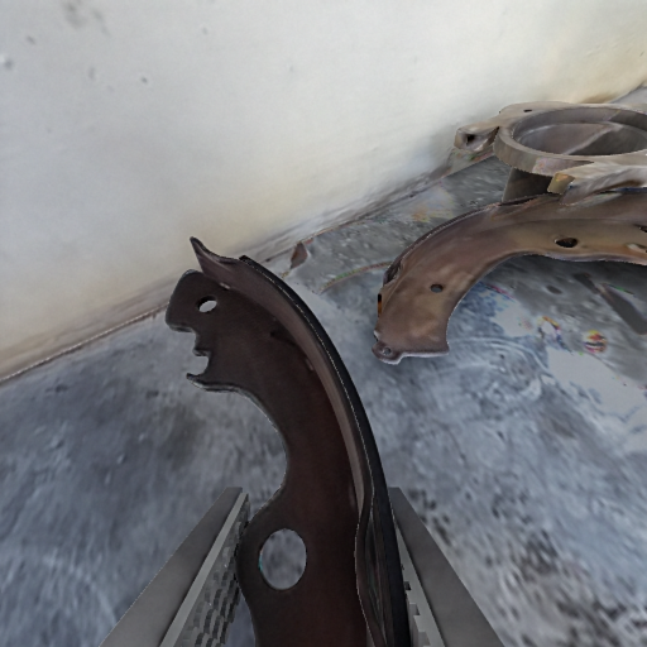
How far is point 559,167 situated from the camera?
5.79 inches

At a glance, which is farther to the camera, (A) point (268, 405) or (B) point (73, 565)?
(B) point (73, 565)

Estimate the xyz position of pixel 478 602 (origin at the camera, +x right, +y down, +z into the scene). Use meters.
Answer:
(0.052, 0.093, 0.089)

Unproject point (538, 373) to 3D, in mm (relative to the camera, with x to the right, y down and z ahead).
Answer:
(105, 24, 131)

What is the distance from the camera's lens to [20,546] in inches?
4.87

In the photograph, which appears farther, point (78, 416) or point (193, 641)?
point (78, 416)

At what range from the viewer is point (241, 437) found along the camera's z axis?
137 millimetres

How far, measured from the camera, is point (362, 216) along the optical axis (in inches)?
9.39

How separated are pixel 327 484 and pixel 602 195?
8.31 inches

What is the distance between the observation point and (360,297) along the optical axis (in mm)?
182

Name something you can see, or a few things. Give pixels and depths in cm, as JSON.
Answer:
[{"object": "rusty brown brake shoe", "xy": [316, 401], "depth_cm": 8.5}]

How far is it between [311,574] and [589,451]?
12.1 cm

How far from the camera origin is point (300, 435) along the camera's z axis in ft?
0.259

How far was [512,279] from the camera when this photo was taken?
0.169 m

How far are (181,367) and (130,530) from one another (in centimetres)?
8.3

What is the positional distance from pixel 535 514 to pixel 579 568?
0.053 ft

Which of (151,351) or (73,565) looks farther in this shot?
(151,351)

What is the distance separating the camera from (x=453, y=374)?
5.44 inches
